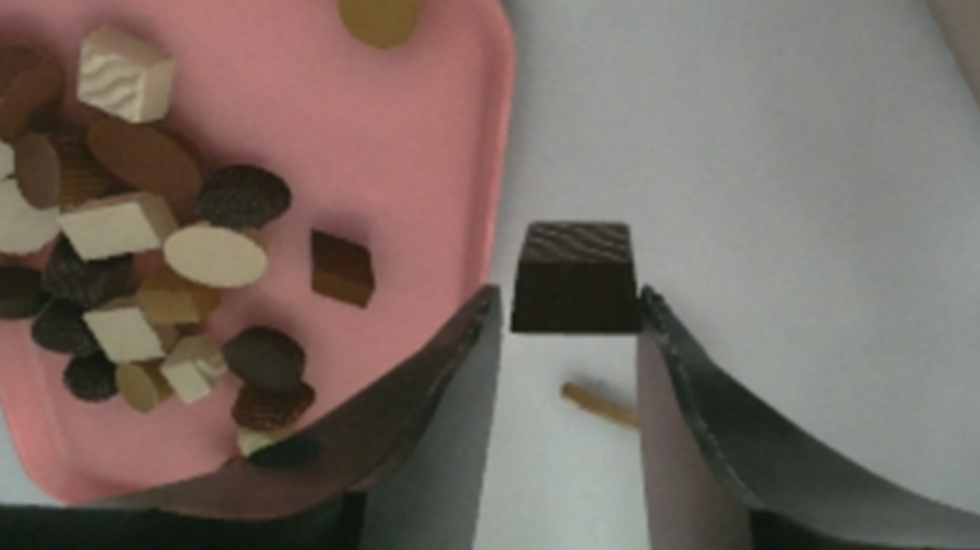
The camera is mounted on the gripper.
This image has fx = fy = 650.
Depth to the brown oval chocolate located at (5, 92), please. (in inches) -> 8.9in
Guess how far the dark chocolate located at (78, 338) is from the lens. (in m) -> 0.284m
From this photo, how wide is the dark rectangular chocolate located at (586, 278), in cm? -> 2.4cm
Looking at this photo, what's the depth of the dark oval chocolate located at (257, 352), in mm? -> 287mm
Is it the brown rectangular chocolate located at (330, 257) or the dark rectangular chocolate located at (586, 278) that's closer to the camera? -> the dark rectangular chocolate
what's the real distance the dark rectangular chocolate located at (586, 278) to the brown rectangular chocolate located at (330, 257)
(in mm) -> 175mm
